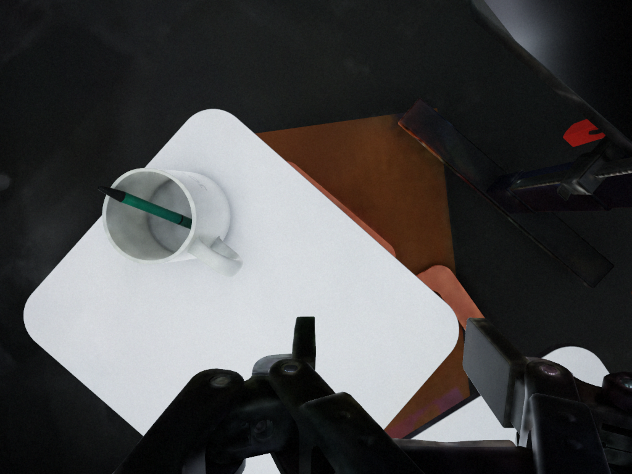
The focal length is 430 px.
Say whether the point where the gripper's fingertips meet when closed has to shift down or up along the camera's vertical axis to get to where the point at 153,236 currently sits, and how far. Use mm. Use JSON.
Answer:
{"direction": "up", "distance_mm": 40}

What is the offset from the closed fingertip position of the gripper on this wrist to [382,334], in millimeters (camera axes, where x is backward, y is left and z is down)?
(-321, -48, 73)

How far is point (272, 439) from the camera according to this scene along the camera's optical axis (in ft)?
0.373

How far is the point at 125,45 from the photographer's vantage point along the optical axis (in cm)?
110.7

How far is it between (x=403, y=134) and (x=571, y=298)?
0.604 meters

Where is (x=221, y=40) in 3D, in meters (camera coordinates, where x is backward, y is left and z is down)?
(-1.097, 0.242, -0.506)

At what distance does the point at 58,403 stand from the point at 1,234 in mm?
486

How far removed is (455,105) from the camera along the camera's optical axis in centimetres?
108.3

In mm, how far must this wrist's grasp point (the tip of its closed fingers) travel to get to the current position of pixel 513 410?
53

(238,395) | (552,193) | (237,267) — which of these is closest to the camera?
(238,395)

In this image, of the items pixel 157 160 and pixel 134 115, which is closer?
pixel 157 160

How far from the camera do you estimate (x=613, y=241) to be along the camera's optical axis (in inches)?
42.82

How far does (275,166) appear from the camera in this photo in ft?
1.590

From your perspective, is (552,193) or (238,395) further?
(552,193)

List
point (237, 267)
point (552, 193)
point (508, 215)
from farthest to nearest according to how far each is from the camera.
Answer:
point (508, 215) > point (552, 193) > point (237, 267)

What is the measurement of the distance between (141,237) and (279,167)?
0.548ft

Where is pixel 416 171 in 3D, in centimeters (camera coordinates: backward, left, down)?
(-109.6, -25.8, -16.9)

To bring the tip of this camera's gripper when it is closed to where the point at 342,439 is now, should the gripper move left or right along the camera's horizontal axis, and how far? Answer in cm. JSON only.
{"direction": "left", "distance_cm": 2.3}

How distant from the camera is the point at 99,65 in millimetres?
1113

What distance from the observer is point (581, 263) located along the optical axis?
1.006m

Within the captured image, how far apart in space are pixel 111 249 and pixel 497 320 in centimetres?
96.0

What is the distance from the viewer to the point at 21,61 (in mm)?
1120

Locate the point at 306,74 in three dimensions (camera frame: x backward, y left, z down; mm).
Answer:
(-1093, 25, -415)

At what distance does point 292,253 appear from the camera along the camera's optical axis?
1.604ft

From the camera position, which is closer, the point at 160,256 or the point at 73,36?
the point at 160,256

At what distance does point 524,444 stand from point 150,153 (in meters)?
1.160

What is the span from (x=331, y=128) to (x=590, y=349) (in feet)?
2.890
